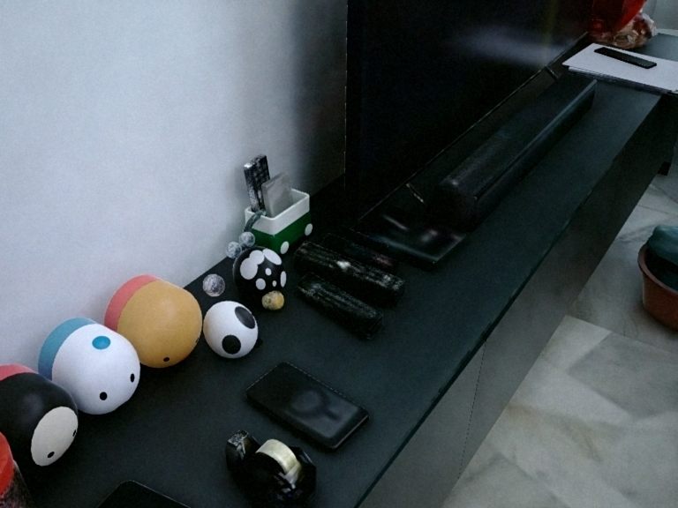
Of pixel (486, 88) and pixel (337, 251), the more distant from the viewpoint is pixel (486, 88).
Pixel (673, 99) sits 6.6 feet from the camera.
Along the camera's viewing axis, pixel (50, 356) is 2.9 feet out.
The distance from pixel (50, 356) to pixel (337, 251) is 1.6 feet.
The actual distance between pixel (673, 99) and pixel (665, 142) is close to 0.6 feet.
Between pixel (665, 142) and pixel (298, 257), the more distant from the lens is pixel (665, 142).
